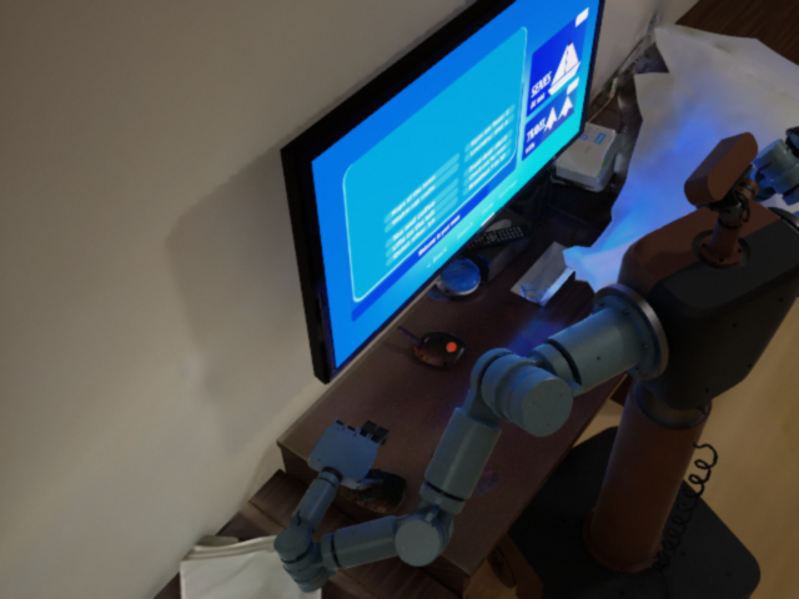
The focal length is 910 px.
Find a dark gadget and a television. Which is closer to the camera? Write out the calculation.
Dark gadget: at (447, 351), depth ~ 207.1 cm
Television: at (499, 66), depth ~ 171.9 cm
Comparison: 171.9 < 207.1
Closer: television
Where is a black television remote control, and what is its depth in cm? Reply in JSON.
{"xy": [522, 233], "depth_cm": 223.7}
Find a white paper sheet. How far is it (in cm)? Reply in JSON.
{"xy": [537, 290], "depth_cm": 223.7}
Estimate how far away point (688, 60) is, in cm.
238.4
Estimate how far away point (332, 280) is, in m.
1.581
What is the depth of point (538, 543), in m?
2.185
